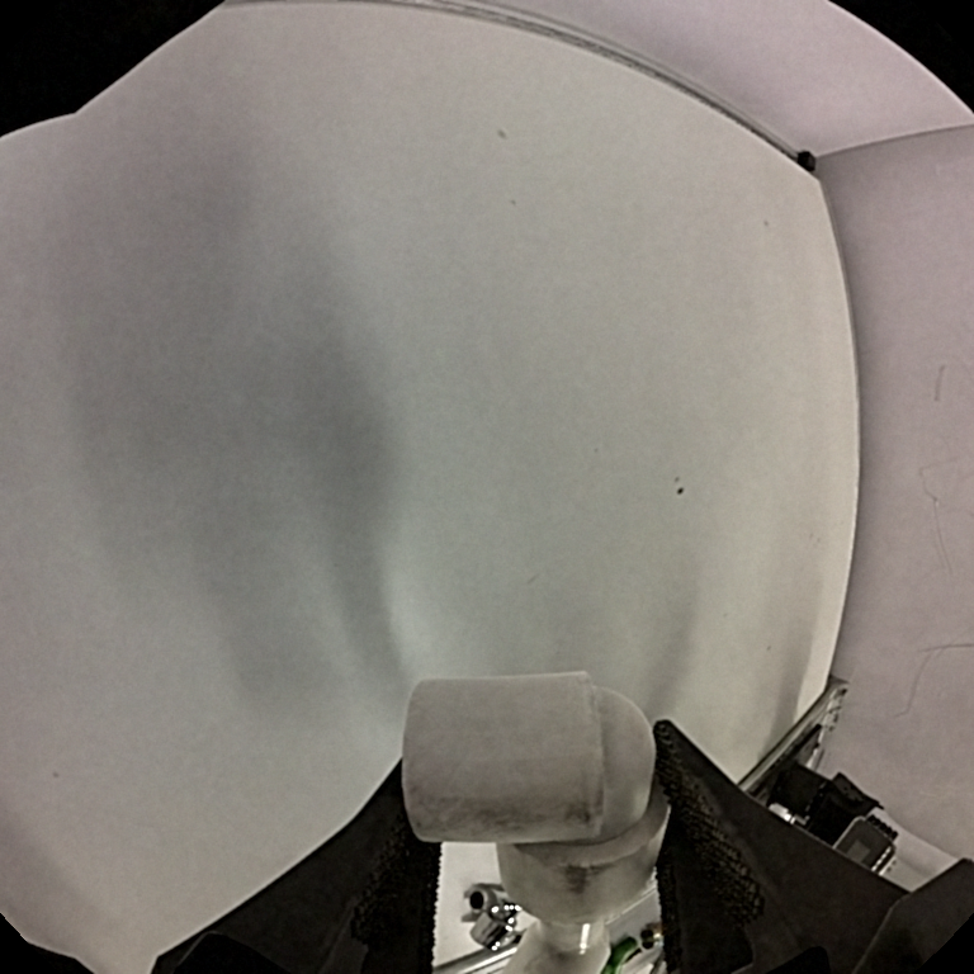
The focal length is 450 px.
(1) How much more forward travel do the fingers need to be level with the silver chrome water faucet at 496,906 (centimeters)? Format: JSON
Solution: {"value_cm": 4}
